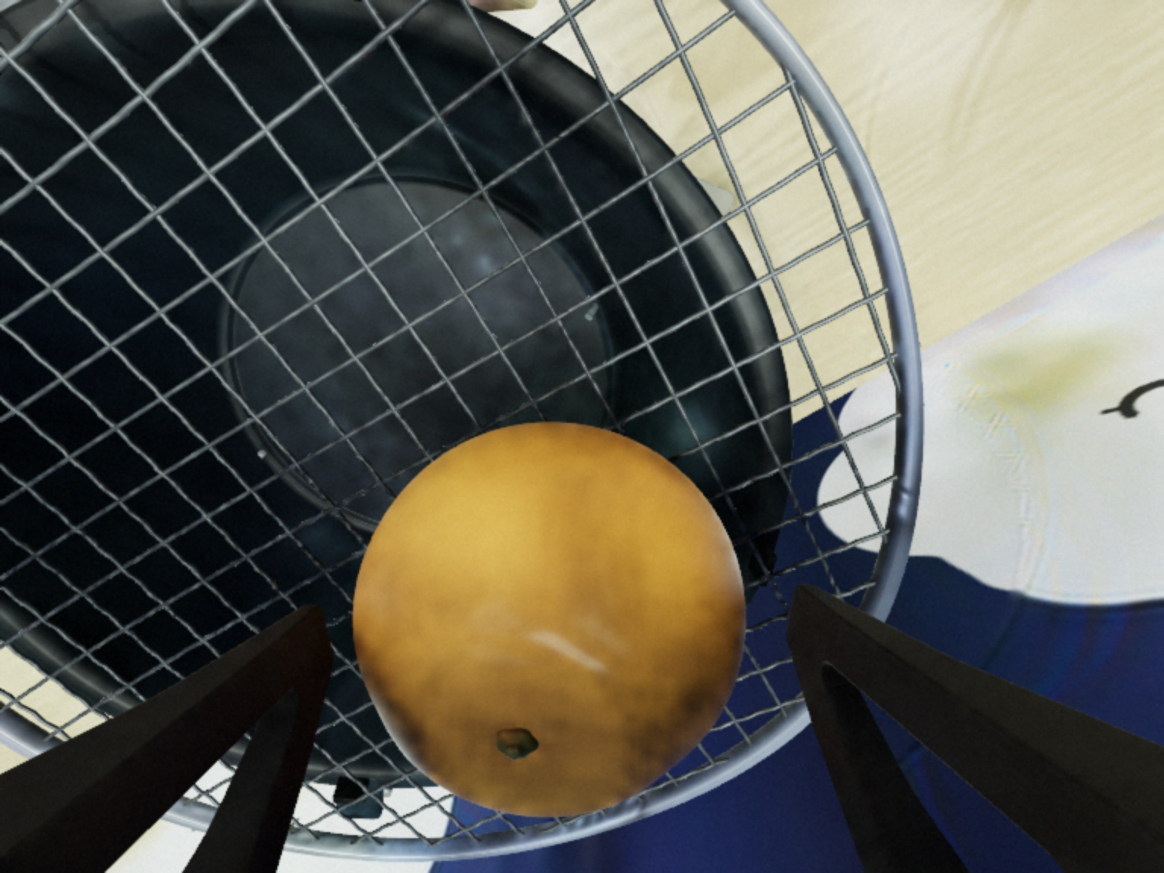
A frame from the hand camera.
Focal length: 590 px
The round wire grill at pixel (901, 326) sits 11.6 cm from the camera.
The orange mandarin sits 8.5 cm from the camera.
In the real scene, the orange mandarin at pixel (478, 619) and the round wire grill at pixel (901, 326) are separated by 9.7 cm, point to point.
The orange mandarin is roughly 6.6 cm across.
